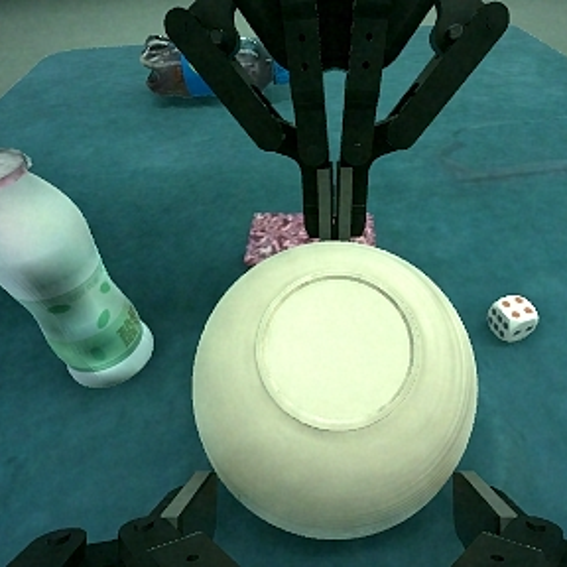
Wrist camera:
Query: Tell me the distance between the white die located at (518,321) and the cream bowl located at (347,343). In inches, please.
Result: 4.7 in
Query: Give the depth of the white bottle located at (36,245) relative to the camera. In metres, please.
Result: 0.144 m
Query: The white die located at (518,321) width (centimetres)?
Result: 2.4 cm
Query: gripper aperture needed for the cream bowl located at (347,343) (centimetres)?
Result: 9.4 cm
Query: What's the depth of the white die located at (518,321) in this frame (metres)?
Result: 0.205 m
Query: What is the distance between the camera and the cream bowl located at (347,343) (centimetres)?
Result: 12.5 cm
